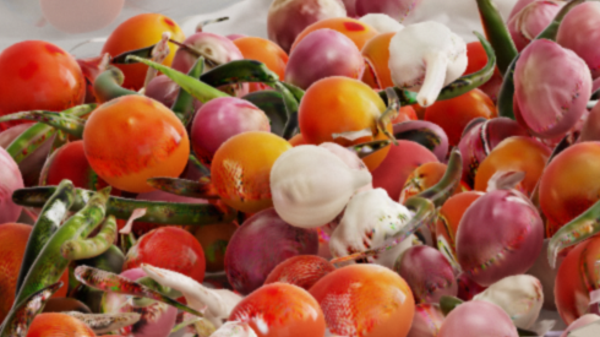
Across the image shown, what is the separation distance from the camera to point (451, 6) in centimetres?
184.5

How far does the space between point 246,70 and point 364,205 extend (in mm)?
196

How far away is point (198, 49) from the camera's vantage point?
1701 millimetres

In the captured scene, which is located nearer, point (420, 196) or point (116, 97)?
point (420, 196)

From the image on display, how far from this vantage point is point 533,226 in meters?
1.443

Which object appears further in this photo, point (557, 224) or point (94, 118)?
point (94, 118)

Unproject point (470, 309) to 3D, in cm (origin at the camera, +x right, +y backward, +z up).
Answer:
(7.2, -138.8, -5.9)

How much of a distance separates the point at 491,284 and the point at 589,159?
70mm

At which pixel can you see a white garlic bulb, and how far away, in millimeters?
(426,48), 1576 millimeters

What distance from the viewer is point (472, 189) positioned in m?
1.577

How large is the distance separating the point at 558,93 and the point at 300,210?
0.137 m

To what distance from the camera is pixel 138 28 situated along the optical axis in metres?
1.764

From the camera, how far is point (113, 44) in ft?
5.799

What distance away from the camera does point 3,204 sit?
153.4 cm

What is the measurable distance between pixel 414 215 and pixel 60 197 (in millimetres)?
161

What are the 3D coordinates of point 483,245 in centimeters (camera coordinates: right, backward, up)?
(8.0, -144.0, -3.4)

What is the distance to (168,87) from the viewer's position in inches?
65.52

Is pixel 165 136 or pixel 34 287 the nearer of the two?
pixel 34 287
